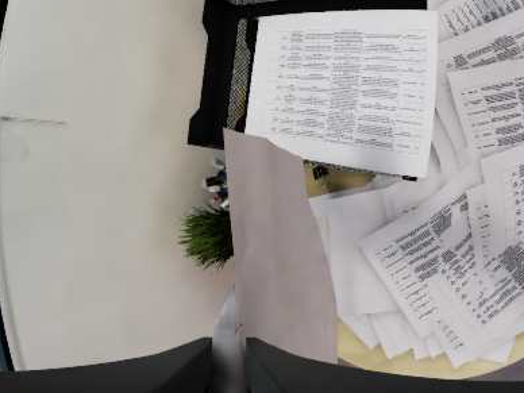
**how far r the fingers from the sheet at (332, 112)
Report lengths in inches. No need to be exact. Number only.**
16

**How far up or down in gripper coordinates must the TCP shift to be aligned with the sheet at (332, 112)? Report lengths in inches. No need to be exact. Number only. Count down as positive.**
-5

